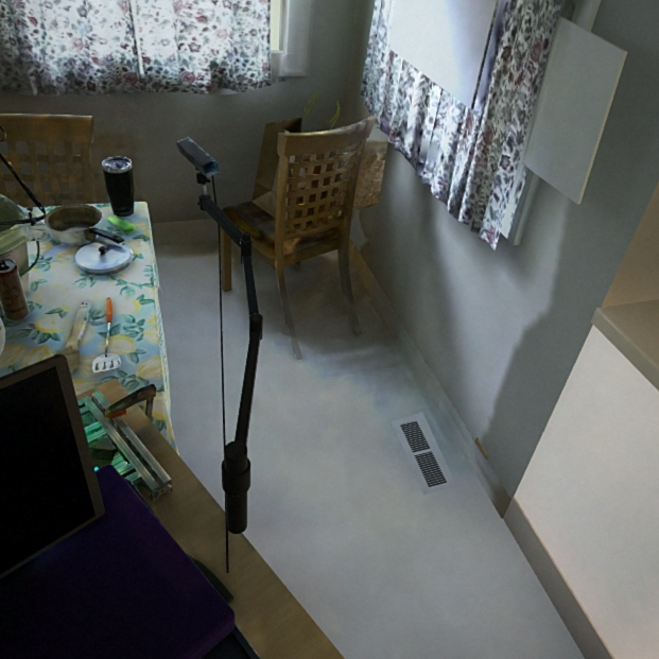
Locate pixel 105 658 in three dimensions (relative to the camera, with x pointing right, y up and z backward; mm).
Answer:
(-240, -351, -661)

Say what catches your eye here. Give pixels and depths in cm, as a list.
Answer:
- black tumbler (116, 183): 182.4 cm
- pale green container (17, 238): 146.0 cm
- saucepan (74, 229): 183.4 cm
- chair (269, 236): 249.2 cm
- drink can (0, 273): 140.6 cm
- round silver pot lid (111, 257): 170.1 cm

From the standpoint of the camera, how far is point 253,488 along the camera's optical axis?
208.5cm

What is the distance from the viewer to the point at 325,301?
9.568ft

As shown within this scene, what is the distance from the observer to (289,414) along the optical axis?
235.2 centimetres

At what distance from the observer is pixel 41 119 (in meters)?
2.00

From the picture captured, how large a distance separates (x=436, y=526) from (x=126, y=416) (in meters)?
1.21

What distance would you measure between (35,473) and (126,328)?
88.0 centimetres

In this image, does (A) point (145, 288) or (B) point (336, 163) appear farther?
(B) point (336, 163)

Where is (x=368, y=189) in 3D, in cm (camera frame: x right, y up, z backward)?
(17.5, 62.7, -267.6)

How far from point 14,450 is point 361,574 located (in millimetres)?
1454

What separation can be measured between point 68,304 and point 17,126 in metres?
0.82

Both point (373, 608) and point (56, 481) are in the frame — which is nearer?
point (56, 481)

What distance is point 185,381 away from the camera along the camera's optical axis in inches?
95.99

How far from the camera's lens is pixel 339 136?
7.058ft

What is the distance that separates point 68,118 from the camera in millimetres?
1997

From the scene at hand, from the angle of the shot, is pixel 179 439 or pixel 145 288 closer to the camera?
pixel 145 288

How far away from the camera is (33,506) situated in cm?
69.4
